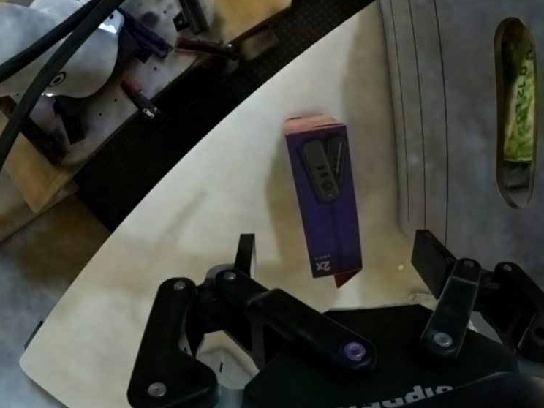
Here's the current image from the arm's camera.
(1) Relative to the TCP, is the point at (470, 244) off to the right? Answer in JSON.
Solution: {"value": true}
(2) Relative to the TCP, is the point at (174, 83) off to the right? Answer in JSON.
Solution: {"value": false}
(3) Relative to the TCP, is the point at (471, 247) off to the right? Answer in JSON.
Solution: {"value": true}
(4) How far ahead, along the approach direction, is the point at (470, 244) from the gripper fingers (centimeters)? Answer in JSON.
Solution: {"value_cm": 1.4}
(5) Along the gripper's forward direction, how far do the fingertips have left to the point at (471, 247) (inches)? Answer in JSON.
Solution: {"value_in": 0.5}
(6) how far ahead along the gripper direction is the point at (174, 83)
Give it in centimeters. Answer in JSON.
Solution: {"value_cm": 37.7}
